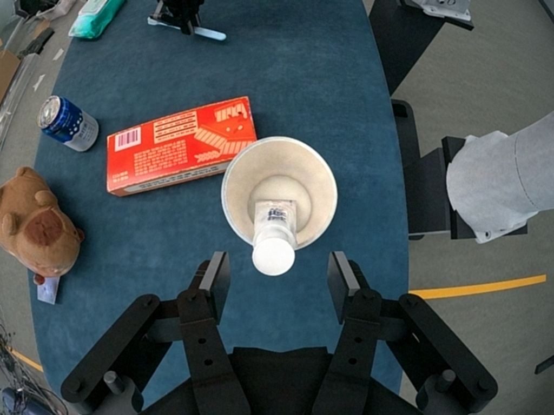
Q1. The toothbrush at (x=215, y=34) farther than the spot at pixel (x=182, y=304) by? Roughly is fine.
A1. around 28 centimetres

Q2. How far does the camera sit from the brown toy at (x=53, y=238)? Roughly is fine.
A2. around 27 centimetres

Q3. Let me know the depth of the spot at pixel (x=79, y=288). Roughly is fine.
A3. around 34 centimetres

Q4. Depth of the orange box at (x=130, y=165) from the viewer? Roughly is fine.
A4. around 32 centimetres

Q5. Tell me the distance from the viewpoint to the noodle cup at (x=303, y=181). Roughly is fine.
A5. around 34 centimetres

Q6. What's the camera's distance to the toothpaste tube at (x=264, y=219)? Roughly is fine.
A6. around 22 centimetres

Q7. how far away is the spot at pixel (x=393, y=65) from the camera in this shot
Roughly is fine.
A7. around 65 centimetres

